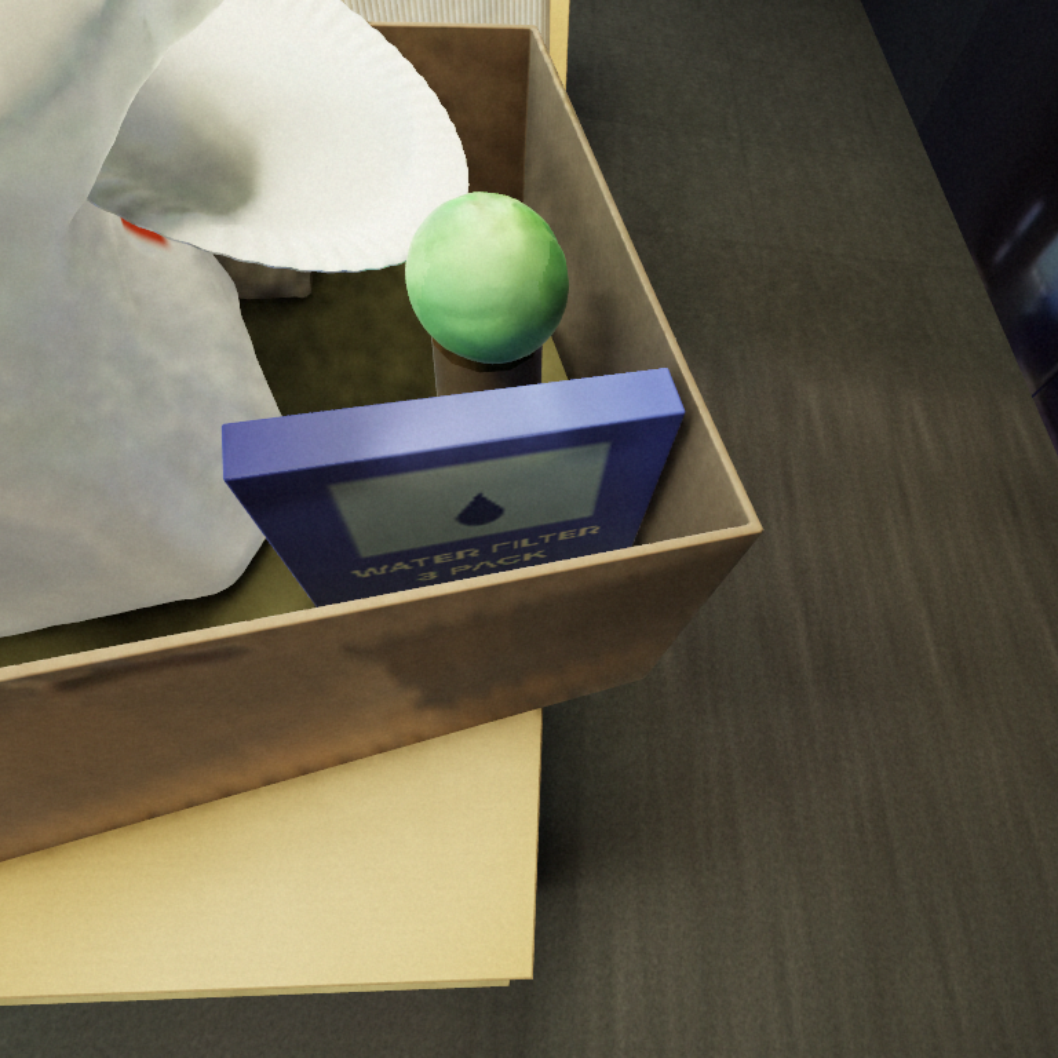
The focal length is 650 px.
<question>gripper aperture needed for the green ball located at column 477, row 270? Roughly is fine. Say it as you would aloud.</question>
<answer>Seven centimetres</answer>
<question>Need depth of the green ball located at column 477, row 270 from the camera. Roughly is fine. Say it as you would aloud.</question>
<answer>Twenty-eight centimetres</answer>
